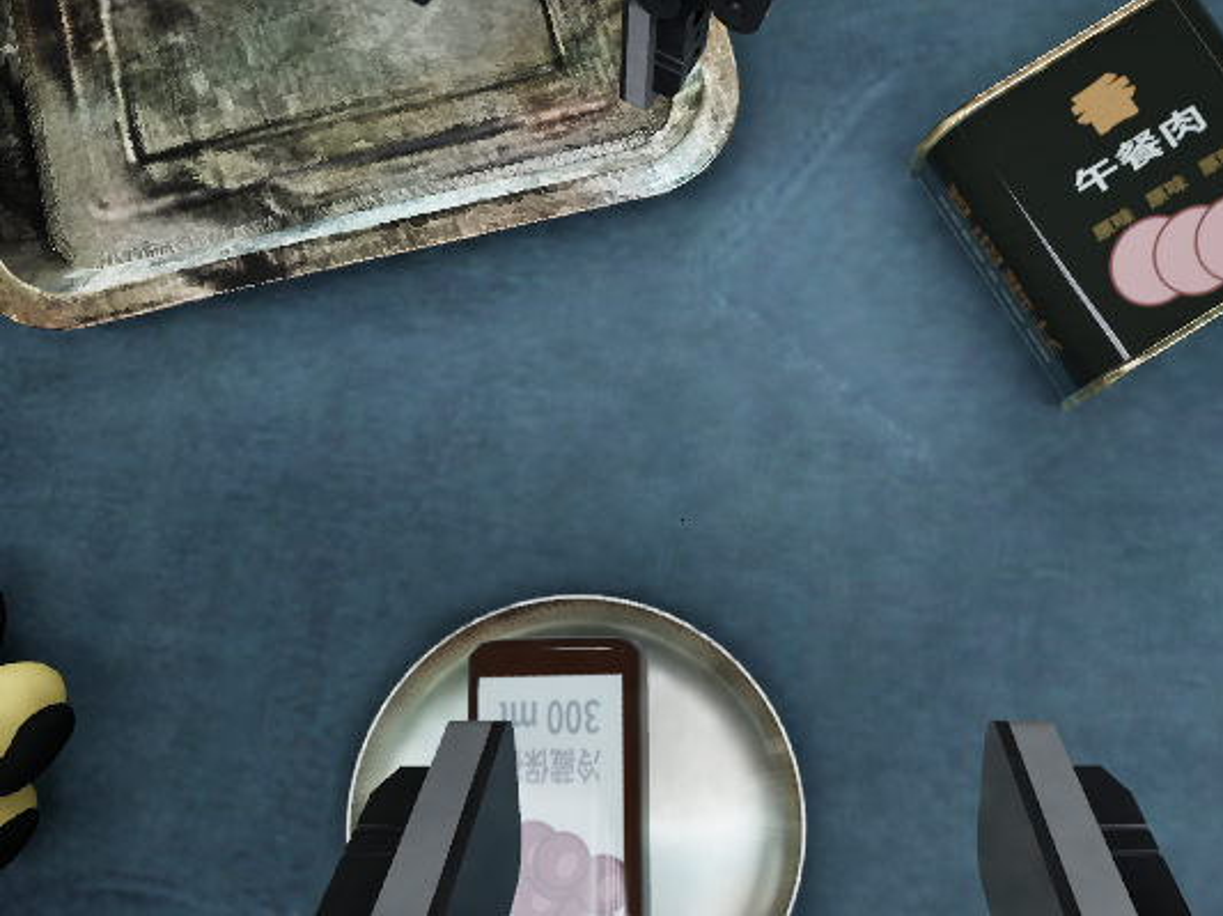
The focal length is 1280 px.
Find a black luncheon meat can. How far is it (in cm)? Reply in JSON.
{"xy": [1088, 212], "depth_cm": 36.4}
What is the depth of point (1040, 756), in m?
0.137
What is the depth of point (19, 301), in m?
0.407
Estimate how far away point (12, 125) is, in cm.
42.5
